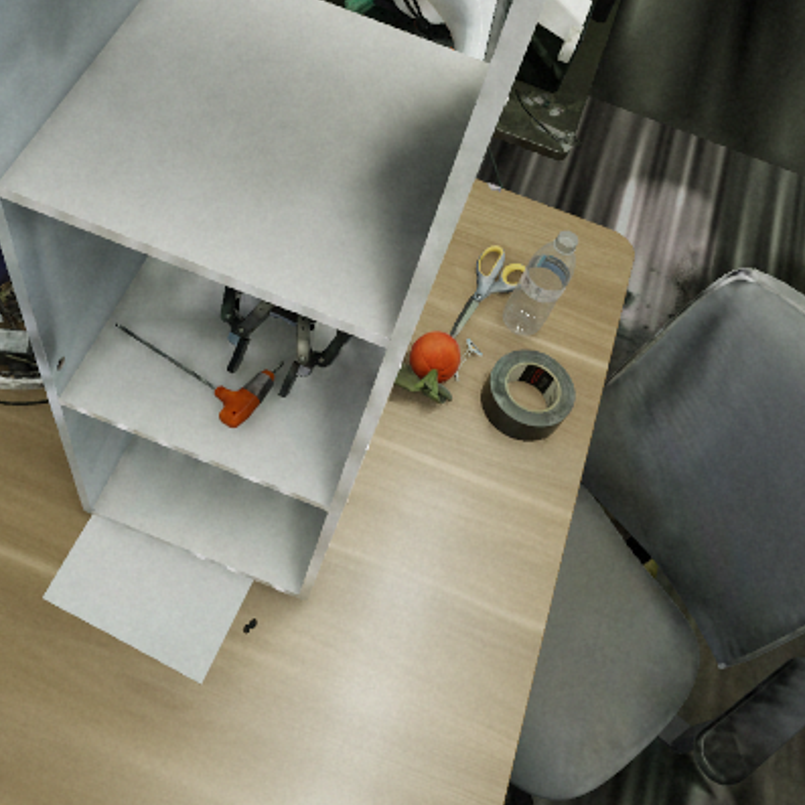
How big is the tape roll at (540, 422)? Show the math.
Physical size ≈ 13.8 cm
Edges: (495, 427), (559, 363)
Size in the image = √((559 − 495)² + (427 − 363)²) = 91 px
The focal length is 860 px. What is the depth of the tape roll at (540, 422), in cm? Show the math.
Distance from the camera = focal length × physical size ÷ size in the image = 860 × 13.8 ÷ 91 = 130.4 cm
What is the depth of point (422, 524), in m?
1.18
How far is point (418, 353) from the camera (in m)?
1.24
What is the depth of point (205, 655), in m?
1.06
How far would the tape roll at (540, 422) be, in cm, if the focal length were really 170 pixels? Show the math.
Distance from the camera = focal length × physical size ÷ size in the image = 170 × 13.8 ÷ 91 = 25.8 cm
